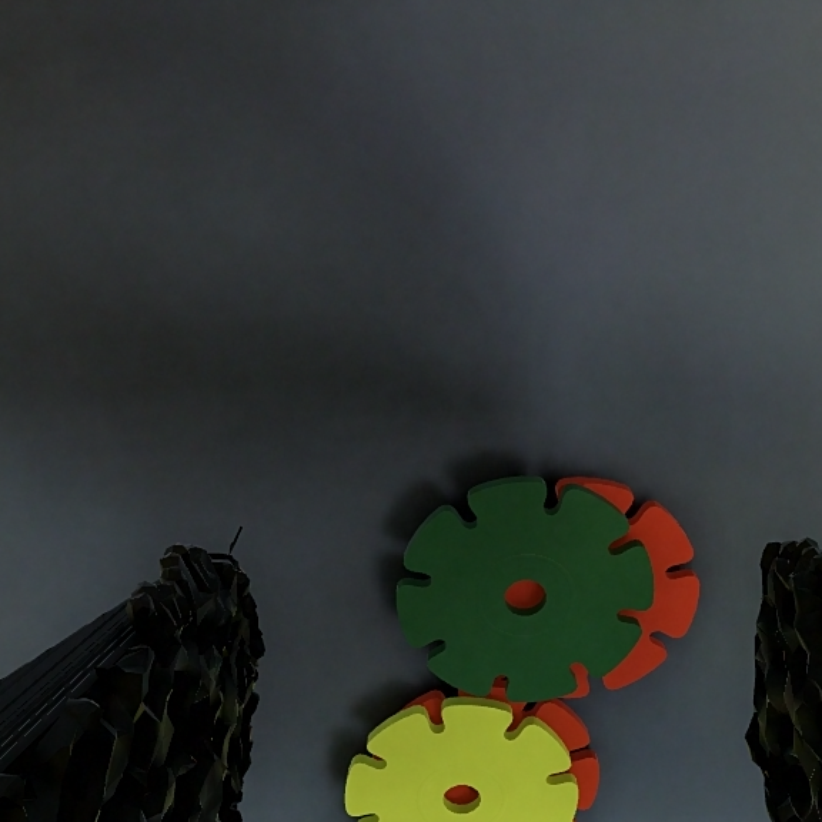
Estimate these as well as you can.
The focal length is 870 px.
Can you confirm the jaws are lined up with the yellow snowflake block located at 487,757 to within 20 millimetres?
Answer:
No
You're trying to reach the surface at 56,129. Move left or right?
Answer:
Left
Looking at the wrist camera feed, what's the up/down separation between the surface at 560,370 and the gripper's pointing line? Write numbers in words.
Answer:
Up by six millimetres
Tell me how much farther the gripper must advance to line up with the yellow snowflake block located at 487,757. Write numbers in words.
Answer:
Twenty-three millimetres
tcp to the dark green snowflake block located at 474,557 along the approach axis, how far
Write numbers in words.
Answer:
Twenty-seven millimetres
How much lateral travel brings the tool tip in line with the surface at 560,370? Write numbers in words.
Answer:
Right by nine millimetres
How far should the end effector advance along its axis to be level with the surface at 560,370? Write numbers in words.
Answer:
Thirty-six millimetres
